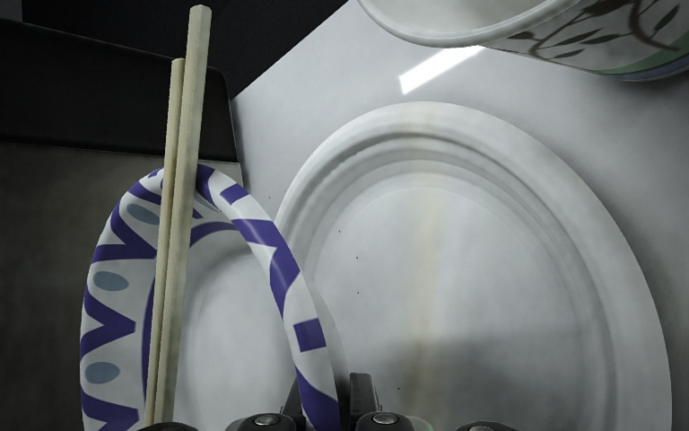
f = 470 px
60 cm — is the spot at (4, 199) closer than that to the camera? -> yes
Say the depth of the wooden chopsticks @ (178, 267). In centimetres, please. Digits only. -> 13.6
From the camera, how far is the spot at (587, 409), in centimetres? Digits only. -> 17.6
What's the distance between the wooden chopsticks @ (178, 267) and the spot at (1, 175), in centimetres? Digits only. -> 18.1
Depth reading at the spot at (521, 317), in centimetres? Digits only. -> 20.0
